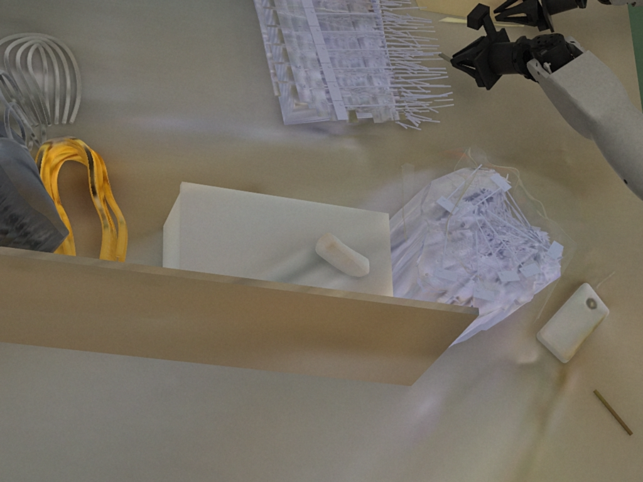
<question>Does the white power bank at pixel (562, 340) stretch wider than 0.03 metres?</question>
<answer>Yes</answer>
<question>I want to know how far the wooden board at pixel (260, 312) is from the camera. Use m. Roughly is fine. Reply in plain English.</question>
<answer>In camera coordinates, the wooden board at pixel (260, 312) has a depth of 2.3 metres.</answer>
